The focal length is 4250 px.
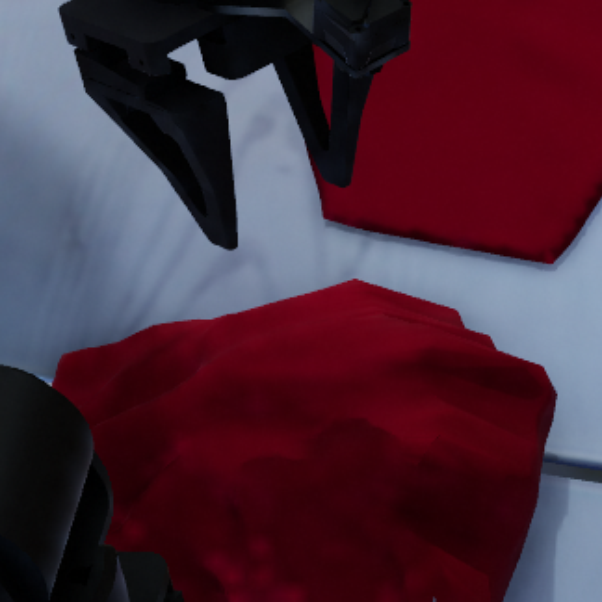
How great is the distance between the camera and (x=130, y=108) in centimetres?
154.2

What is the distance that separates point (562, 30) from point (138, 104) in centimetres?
35.2

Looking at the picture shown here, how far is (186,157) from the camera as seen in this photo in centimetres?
152.1

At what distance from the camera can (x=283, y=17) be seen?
151.2 cm

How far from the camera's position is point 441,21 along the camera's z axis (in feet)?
5.972

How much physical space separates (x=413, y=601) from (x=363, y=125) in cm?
29.4

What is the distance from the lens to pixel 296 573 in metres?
1.561

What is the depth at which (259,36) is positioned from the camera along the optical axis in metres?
1.506

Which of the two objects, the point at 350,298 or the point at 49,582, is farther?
the point at 350,298

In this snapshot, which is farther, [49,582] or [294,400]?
[294,400]

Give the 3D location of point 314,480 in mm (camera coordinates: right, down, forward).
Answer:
(5, 66, 1566)

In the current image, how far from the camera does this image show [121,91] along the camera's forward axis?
1.521m

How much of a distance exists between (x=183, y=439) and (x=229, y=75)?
15.6cm

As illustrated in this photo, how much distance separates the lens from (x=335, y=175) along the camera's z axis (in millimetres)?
1581

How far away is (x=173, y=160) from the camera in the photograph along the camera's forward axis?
1552 mm

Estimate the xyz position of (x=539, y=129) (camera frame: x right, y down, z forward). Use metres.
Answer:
(0.100, -0.072, 1.779)

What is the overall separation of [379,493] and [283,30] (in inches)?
7.01

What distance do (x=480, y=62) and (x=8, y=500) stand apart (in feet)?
2.102

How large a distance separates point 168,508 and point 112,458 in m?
0.030

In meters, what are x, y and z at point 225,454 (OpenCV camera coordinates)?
(-0.028, 0.057, 1.581)
